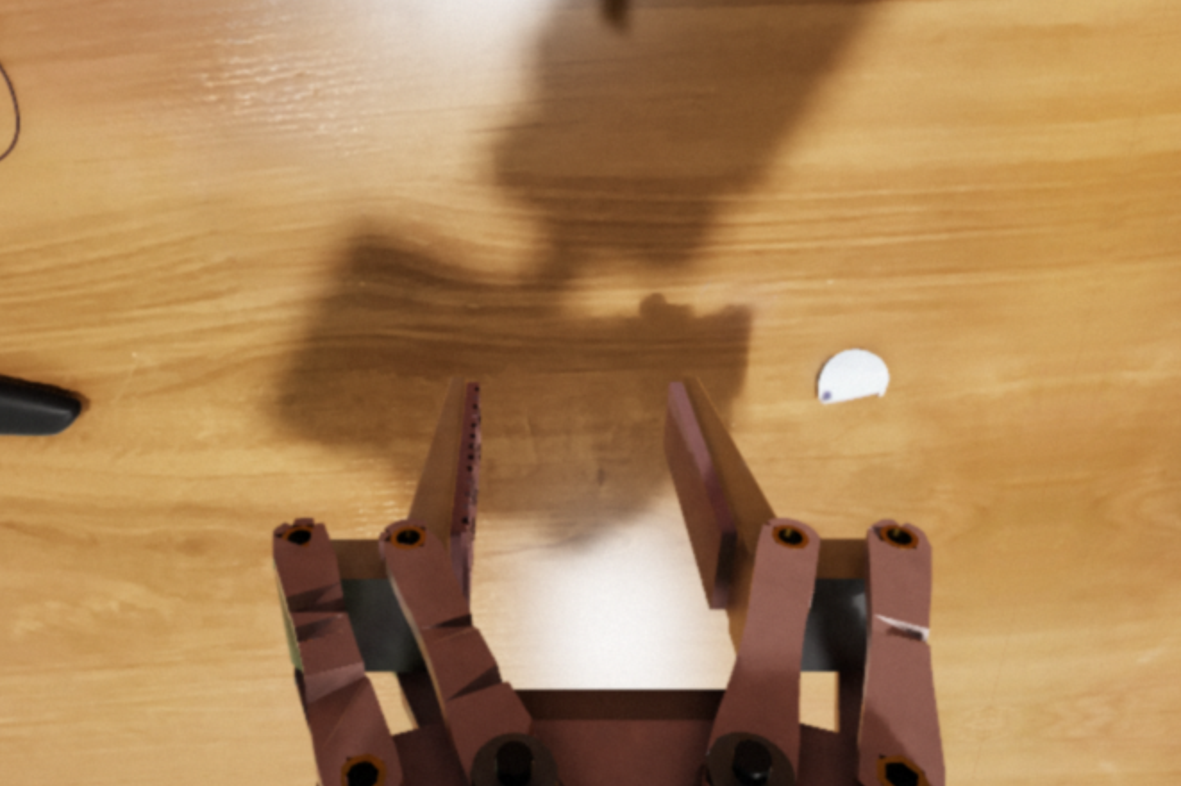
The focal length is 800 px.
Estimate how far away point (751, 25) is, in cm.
22.8
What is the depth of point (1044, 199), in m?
0.252
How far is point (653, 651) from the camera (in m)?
0.344
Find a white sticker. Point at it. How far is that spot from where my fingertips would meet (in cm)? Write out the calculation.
Where the fingertips would meet: at (572, 411), depth ≈ 20.1 cm
White sticker: at (849, 374), depth ≈ 27.5 cm
Ahead = object depth − fingertip depth = 27.5 − 20.1 = 7.4 cm
Right of the fingertips ≈ 10.0 cm
Down from the fingertips ≈ -0.7 cm
Distance = √(ahead² + right² + down²) = √(7.4² + 10.0² + (-0.7)²) = 12.5 cm
